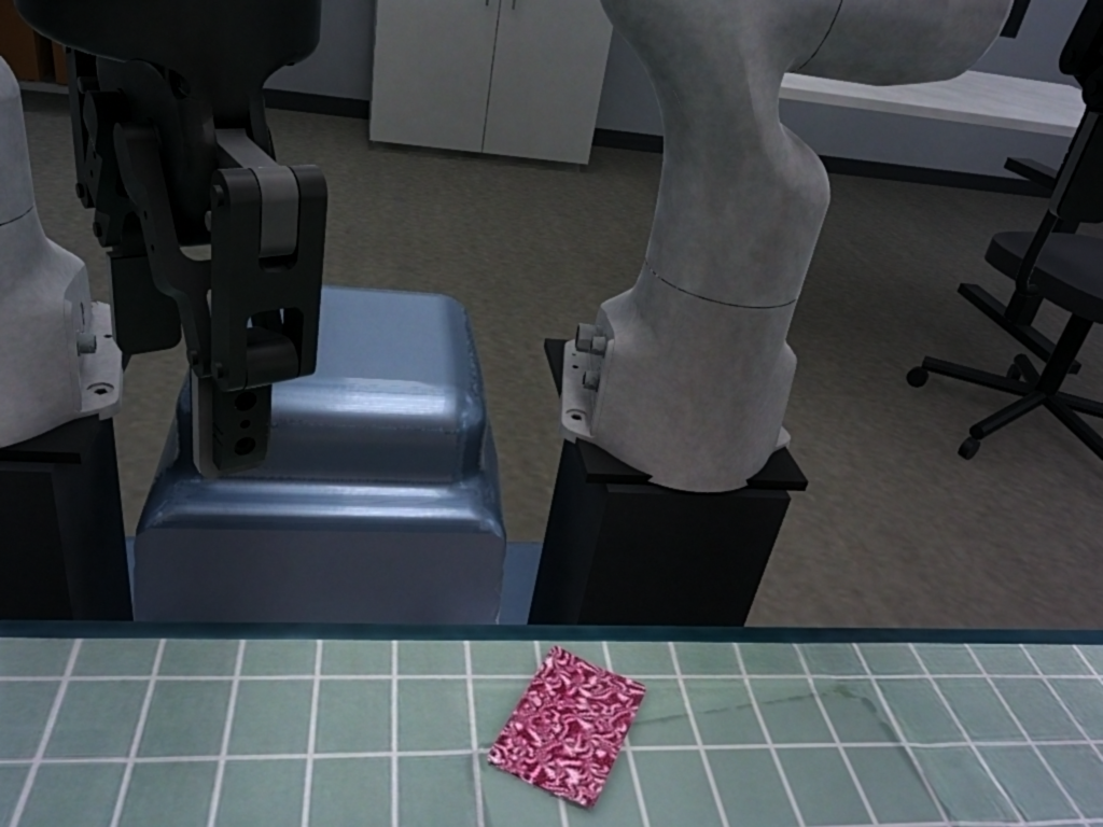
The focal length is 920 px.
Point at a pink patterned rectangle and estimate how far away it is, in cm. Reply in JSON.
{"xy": [549, 750], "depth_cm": 44.9}
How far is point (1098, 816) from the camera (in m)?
0.470
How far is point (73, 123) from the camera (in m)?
0.303
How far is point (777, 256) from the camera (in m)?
0.584
